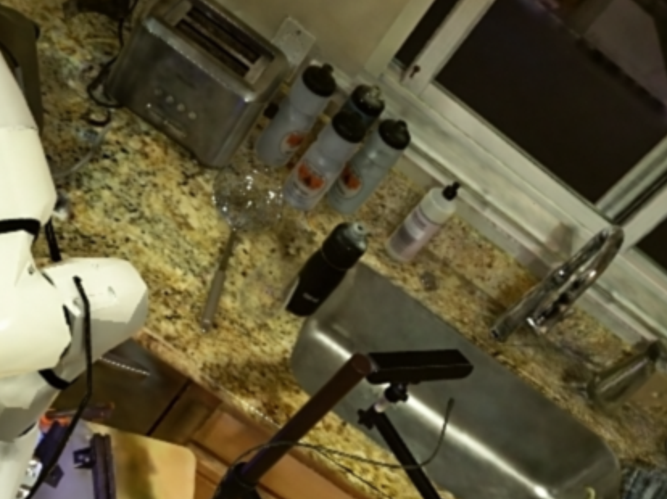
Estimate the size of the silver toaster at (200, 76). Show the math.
Actual size: about 26.1 cm
Opposite edges: (133, 26), (259, 120)
Size in pixels = sqrt((259 - 133)^2 + (120 - 26)^2) = 157 px
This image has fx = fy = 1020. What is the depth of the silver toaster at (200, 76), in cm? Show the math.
Distance from the camera = focal length * actual size / size in pixels = 1020 * 26.1 / 157 = 169.6 cm
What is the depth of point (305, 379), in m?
2.112
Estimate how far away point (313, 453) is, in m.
1.710
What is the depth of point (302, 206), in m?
1.976
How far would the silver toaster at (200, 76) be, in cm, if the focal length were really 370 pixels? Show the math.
Distance from the camera = focal length * actual size / size in pixels = 370 * 26.1 / 157 = 61.5 cm
